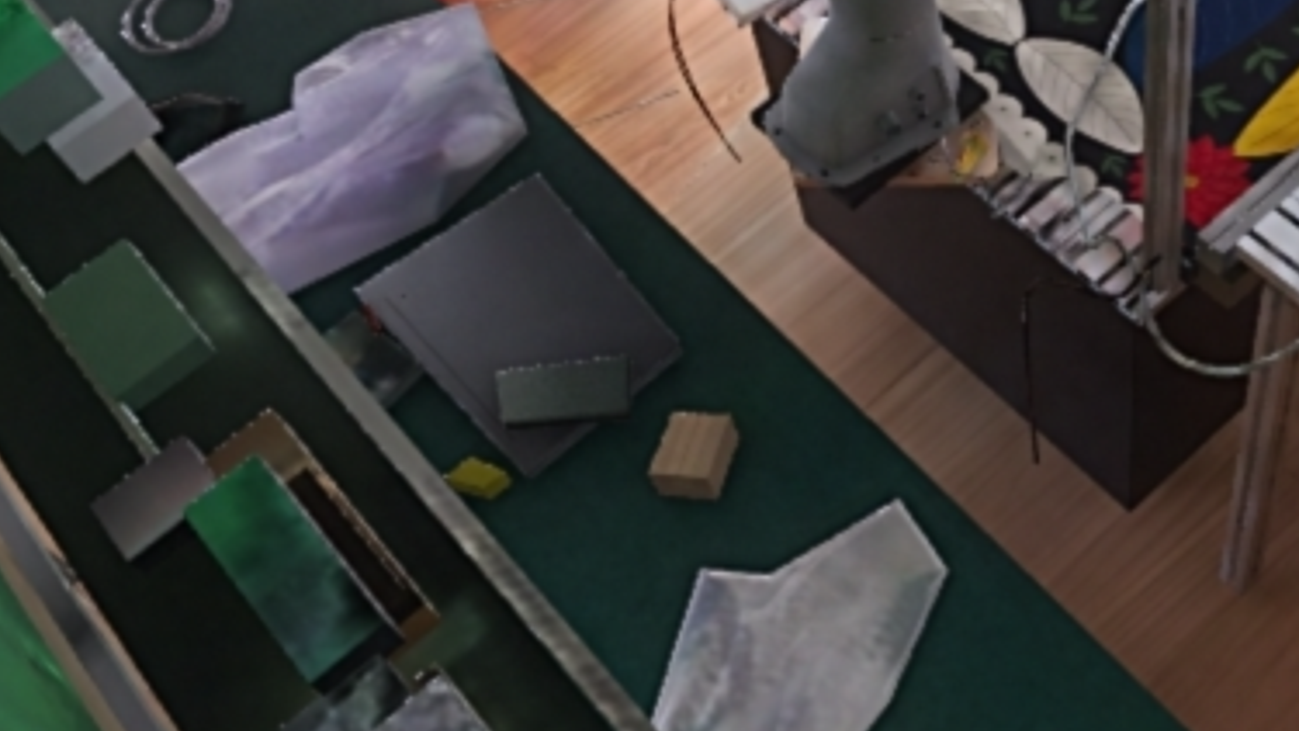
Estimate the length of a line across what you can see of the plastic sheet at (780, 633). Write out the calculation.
Actual size ≈ 22.1 cm
Opposite edges: (700, 571), (879, 711)
Apparent size = √((879 - 700)² + (711 - 571)²) = 227 px
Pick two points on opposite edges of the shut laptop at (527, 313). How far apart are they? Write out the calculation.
Actual size ≈ 21.9 cm
Opposite edges: (443, 385), (602, 251)
Apparent size = √((602 - 443)² + (385 - 251)²) = 208 px
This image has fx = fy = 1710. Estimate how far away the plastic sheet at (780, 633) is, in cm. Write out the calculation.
Depth = focal length · actual size / apparent size = 1710 · 22.1 / 227 = 166.5 cm
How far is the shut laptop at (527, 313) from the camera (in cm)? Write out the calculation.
Depth = focal length · actual size / apparent size = 1710 · 21.9 / 208 = 180.0 cm
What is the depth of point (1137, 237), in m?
1.780
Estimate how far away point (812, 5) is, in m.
2.010
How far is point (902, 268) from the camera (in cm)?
239.9
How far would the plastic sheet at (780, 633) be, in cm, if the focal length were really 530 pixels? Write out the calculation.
Depth = focal length · actual size / apparent size = 530 · 22.1 / 227 = 51.6 cm
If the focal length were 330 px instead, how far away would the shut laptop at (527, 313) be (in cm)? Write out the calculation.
Depth = focal length · actual size / apparent size = 330 · 21.9 / 208 = 34.7 cm
